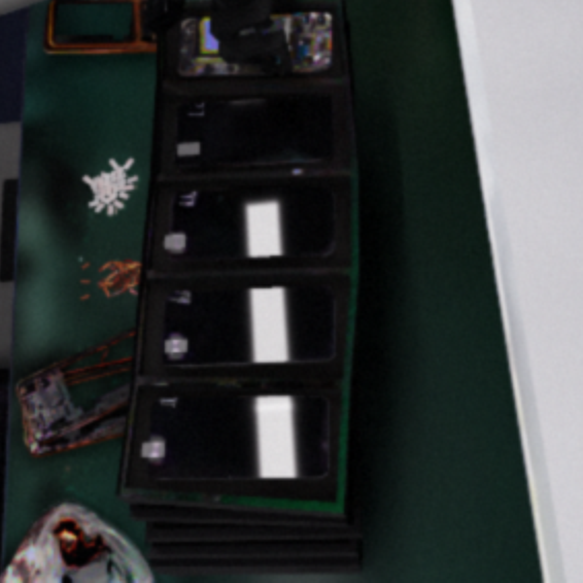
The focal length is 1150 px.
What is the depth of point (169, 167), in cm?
116.7
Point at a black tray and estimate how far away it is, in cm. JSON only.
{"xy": [293, 501], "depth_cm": 98.8}
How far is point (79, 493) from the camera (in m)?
1.25
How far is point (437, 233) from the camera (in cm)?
134.9
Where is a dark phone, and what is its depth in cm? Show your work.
Position in the image: (200, 330)
Edges: (163, 330), (335, 323)
Size in pixels = √((335 − 163)² + (330 − 323)²) = 172 px
Real size ≈ 16.2 cm
Depth = focal length × real size / size in pixels = 1150 × 16.2 / 172 = 108.3 cm
